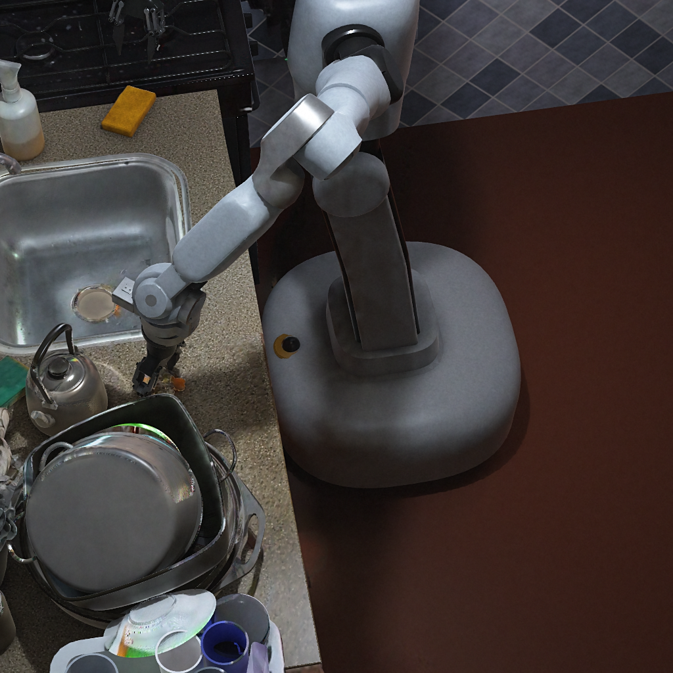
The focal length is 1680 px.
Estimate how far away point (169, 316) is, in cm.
256.5
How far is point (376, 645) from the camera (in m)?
3.545
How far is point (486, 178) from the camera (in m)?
4.314
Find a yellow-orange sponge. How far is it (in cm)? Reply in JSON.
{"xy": [116, 121], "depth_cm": 318.4}
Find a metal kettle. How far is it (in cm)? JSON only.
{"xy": [48, 417], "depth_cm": 272.4}
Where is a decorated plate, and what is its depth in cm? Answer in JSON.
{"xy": [136, 642], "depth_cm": 240.7}
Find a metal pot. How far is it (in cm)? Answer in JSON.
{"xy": [114, 505], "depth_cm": 249.3}
